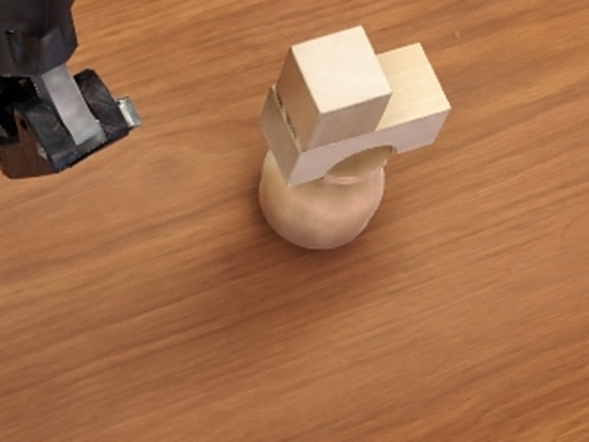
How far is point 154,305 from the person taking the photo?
77.4 centimetres

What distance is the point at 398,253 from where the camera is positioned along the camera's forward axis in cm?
80.1

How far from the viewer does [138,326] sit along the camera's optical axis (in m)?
0.769

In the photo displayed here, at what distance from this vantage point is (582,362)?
2.605 ft

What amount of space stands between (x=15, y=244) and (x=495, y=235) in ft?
0.633

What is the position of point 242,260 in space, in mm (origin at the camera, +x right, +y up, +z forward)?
(-20, -16, 789)

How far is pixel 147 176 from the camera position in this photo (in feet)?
2.618

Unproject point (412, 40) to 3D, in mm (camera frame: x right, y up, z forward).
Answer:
(50, 76, 846)

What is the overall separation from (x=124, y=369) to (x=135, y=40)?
14.6cm

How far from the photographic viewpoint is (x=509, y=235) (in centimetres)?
81.3

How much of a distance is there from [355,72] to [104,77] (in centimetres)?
15.3

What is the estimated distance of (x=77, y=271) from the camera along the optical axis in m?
0.775

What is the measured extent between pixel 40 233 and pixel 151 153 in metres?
0.058

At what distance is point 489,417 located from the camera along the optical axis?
77.7 cm
